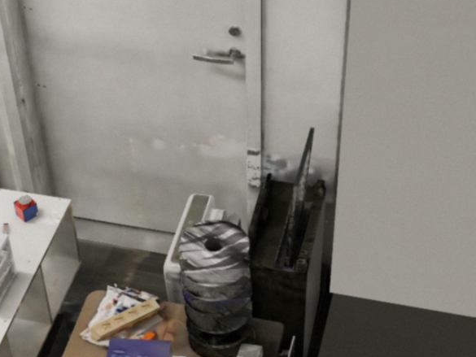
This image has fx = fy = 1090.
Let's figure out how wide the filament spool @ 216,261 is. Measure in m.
Approx. 0.19 m.
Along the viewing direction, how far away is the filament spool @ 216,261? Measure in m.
Approx. 3.03 m.
